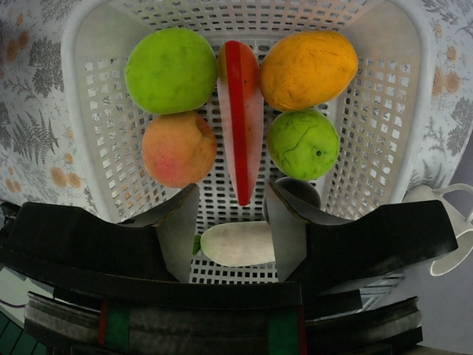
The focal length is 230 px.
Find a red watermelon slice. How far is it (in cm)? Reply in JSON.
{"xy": [241, 153], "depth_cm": 18.8}
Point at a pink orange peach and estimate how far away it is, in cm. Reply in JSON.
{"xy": [174, 156], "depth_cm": 17.7}
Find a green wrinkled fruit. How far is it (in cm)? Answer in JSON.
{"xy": [314, 141], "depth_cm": 17.1}
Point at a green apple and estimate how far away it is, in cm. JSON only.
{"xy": [152, 70], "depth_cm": 13.8}
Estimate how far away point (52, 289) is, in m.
0.584
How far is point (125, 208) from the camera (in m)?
0.206
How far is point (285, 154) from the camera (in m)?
0.182
